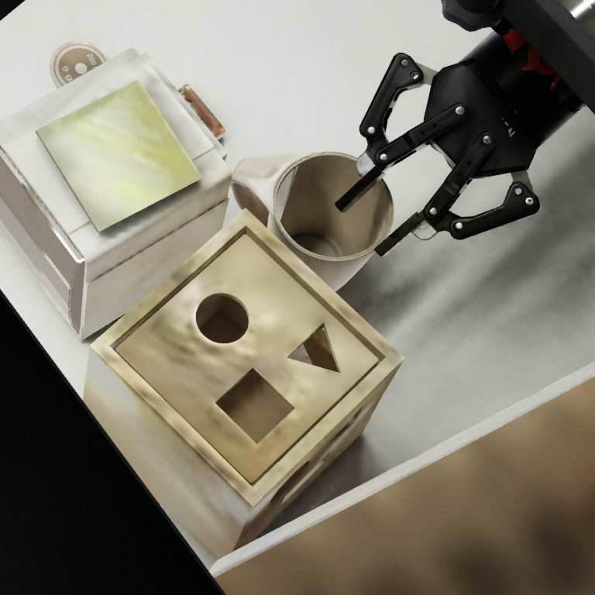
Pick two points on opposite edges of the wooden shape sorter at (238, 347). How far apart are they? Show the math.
Physical size ≈ 11.8 cm
Edges: (181, 290), (315, 423)
Size in pixels = sqrt((315 - 181)^2 + (423 - 290)^2) = 189 px
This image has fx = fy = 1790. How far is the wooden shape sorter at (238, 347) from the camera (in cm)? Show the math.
Distance = focal length * physical size / size in pixels = 1790 * 11.8 / 189 = 111.8 cm
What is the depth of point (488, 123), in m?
1.144
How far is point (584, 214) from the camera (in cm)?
133.0
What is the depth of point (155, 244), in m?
1.163
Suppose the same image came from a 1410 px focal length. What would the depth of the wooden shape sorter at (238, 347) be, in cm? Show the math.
Distance = focal length * physical size / size in pixels = 1410 * 11.8 / 189 = 88.0 cm
